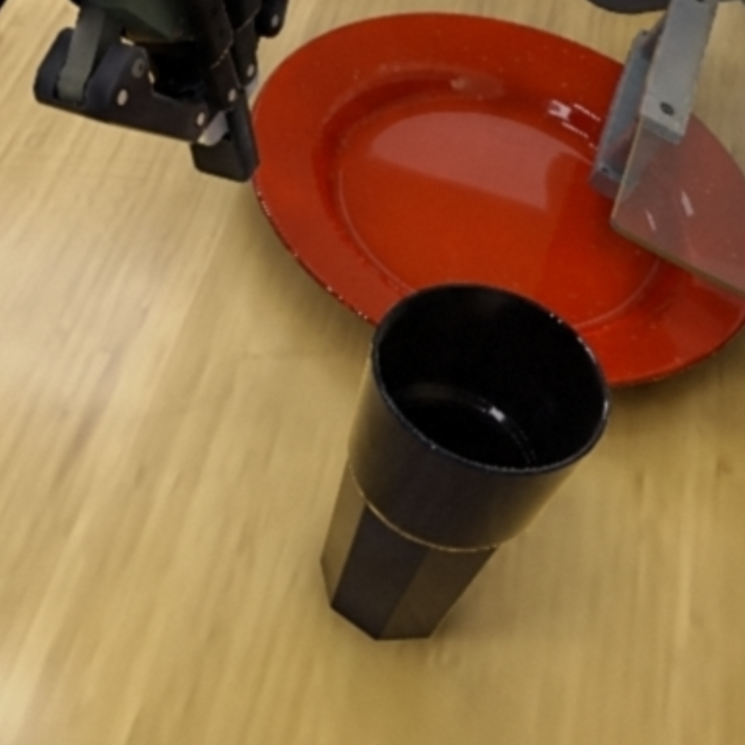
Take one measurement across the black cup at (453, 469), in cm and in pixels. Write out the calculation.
True size ≈ 7.1 cm
Opposite edges: (358, 393), (527, 528)
Size in the image = √((527 − 358)² + (528 − 393)²) = 216 px
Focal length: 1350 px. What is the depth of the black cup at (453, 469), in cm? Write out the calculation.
Depth = focal length × true size / size in the image = 1350 × 7.1 / 216 = 44.4 cm
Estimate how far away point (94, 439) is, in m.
0.545
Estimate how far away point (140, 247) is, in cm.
61.7
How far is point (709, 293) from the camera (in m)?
0.630
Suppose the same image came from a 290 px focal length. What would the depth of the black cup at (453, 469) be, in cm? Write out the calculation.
Depth = focal length × true size / size in the image = 290 × 7.1 / 216 = 9.5 cm
